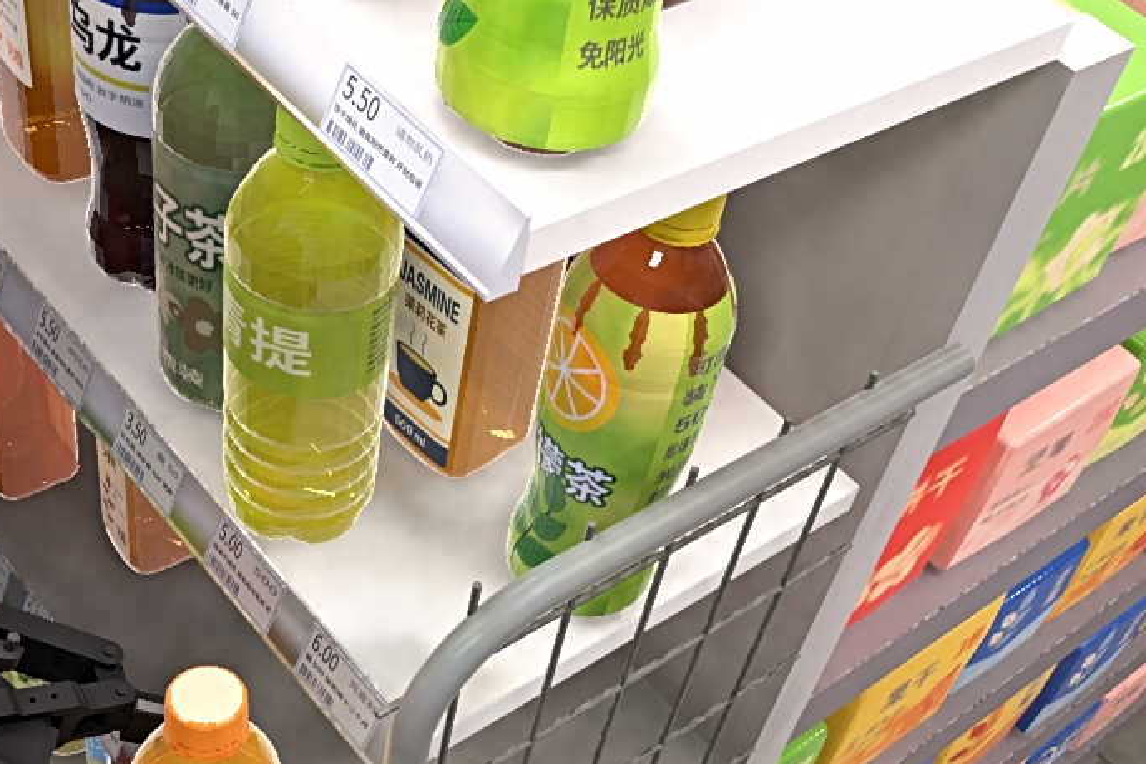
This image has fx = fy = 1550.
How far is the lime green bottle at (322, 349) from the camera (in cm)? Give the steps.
Real size ≈ 6.3 cm
Edge pixels: (222, 338), (390, 357)
Apparent size = √((390 - 222)² + (357 - 338)²) = 169 px
Depth = focal length × real size / apparent size = 1550 × 6.3 / 169 = 57.8 cm
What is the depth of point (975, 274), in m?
0.64
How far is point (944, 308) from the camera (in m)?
0.66
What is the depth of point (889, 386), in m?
0.64
